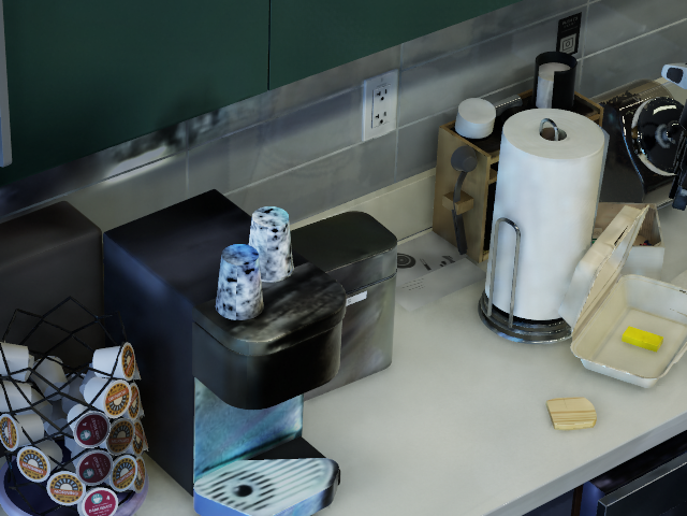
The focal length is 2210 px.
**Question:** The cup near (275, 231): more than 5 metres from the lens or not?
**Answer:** no

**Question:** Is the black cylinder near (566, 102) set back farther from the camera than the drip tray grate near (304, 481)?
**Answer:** yes

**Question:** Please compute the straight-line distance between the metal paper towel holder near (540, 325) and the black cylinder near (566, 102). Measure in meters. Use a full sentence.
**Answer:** The metal paper towel holder near (540, 325) and the black cylinder near (566, 102) sit about 0.40 metres from each other.

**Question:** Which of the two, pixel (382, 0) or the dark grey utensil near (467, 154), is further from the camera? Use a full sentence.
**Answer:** Of pixel (382, 0) and the dark grey utensil near (467, 154), the more distant from the viewpoint is the dark grey utensil near (467, 154).

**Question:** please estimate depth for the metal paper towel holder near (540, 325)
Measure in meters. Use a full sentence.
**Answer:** The z-distance from the camera to the metal paper towel holder near (540, 325) is 3.35 metres.

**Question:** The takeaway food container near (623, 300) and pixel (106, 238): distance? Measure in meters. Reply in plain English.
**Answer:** Straight-line distance, the takeaway food container near (623, 300) to pixel (106, 238): 0.89 metres.

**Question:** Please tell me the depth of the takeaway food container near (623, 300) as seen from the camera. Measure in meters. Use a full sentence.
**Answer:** Along the camera's viewing axis, the takeaway food container near (623, 300) is 3.44 metres out.

